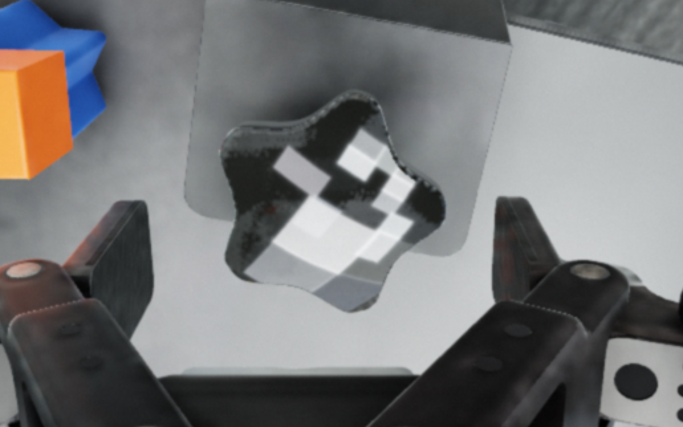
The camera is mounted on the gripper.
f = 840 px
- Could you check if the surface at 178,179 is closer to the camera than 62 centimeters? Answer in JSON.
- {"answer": true}
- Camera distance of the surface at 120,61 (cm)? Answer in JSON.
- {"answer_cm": 26.7}
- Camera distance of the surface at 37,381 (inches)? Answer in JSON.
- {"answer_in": 3.7}
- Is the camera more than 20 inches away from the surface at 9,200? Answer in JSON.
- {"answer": false}
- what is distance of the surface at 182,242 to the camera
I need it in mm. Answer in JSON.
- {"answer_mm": 290}
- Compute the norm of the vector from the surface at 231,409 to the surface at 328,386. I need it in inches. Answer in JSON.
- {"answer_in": 0.5}
